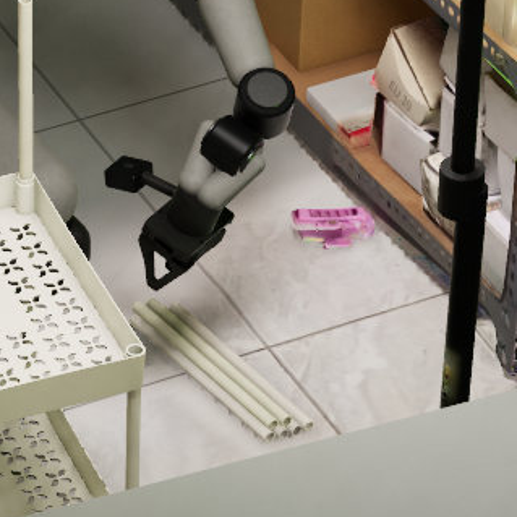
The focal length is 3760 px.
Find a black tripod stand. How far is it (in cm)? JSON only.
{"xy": [462, 192], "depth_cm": 326.9}
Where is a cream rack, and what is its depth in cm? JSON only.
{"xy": [31, 211], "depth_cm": 419.0}
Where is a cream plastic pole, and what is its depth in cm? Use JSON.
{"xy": [166, 316], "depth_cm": 444.9}
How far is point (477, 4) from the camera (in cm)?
316.1
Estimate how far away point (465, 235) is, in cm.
330.0
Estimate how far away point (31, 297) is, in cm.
407.6
